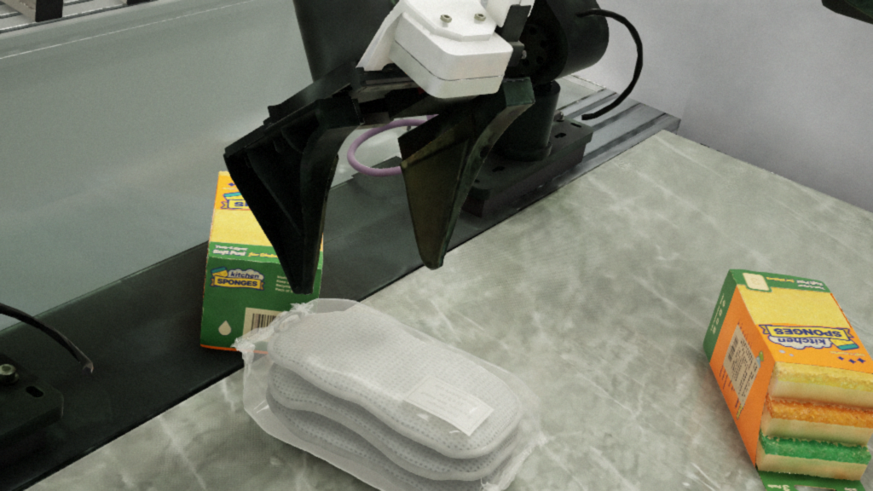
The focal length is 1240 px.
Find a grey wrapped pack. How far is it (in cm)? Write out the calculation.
Position in the image: (424, 429)
Opposite edges: (240, 336), (522, 466)
Apparent span = √((522 − 240)² + (466 − 336)²) = 311 px
True span ≈ 17.9 cm
Depth = focal length × true span ÷ apparent span = 1240 × 17.9 ÷ 311 = 71.4 cm
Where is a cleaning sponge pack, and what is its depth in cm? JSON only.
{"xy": [794, 413], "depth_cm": 75.7}
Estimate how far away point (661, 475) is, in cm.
74.7
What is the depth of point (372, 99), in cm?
67.1
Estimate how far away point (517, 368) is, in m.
0.82
